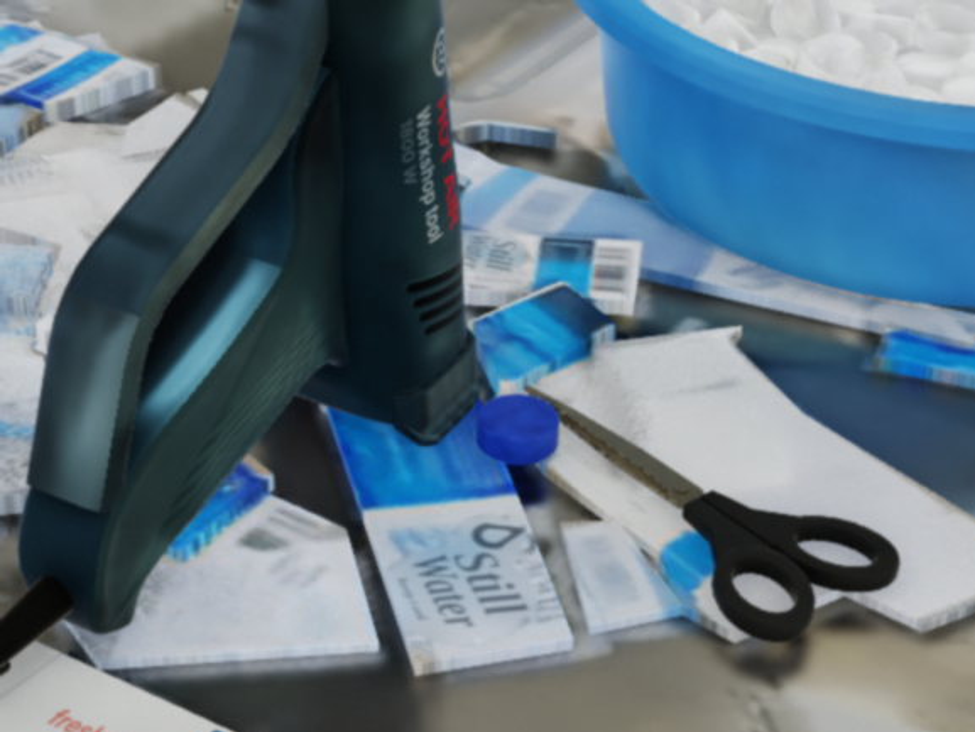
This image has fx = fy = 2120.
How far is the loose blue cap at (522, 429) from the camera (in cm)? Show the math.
Actual size ≈ 2.9 cm
Edge pixels: (476, 429), (559, 429)
Apparent size = 559 - 476 = 83 px
Distance = focal length * actual size / apparent size = 2120 * 2.9 / 83 = 74.1 cm
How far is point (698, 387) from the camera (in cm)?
78.4
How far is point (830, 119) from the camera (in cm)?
76.7
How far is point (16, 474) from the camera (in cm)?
71.7
